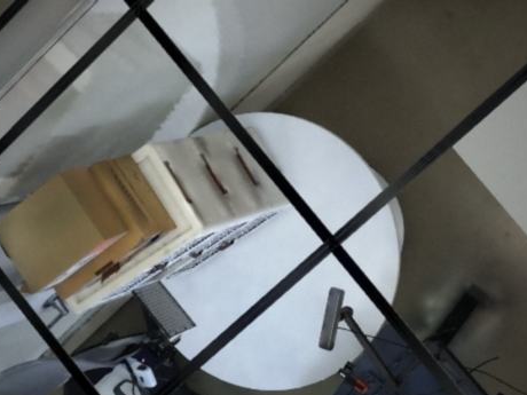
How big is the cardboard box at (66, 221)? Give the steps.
Actual size ≈ 30.4 cm
Edge pixels: (12, 262), (105, 193)
Size in pixels = √((105 - 12)² + (262 - 193)²) = 116 px
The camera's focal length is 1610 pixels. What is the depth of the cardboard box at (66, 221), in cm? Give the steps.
Depth = focal length × actual size / size in pixels = 1610 × 30.4 / 116 = 421.9 cm
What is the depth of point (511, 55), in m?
5.640
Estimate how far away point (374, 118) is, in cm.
583.6
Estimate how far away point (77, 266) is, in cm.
426.1
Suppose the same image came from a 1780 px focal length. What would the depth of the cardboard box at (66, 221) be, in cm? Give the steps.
Depth = focal length × actual size / size in pixels = 1780 × 30.4 / 116 = 466.5 cm
